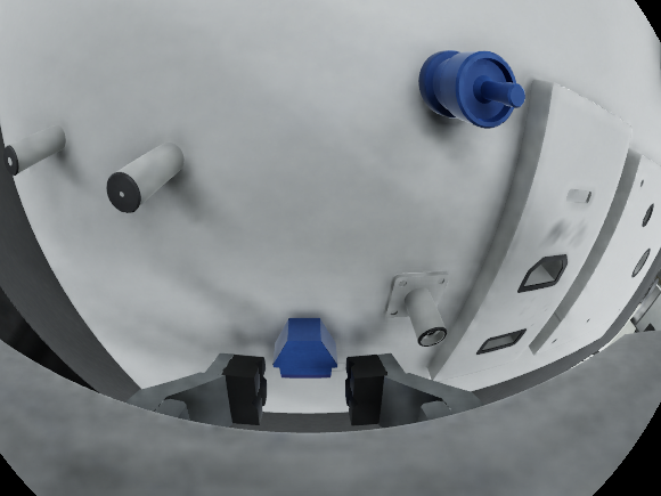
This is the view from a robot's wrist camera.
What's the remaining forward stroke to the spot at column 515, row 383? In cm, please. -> 7.4 cm in the pointing direction.
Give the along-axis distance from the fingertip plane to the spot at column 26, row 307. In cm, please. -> Around 2.3 cm forward.
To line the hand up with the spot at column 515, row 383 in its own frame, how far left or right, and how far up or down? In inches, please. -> It's 6.9 in right and 3.3 in down in the gripper's frame.
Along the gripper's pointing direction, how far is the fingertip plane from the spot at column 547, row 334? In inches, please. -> The spot at column 547, row 334 is 0.3 in ahead.
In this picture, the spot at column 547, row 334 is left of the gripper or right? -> It's right for the spot at column 547, row 334.
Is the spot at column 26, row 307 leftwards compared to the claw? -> yep
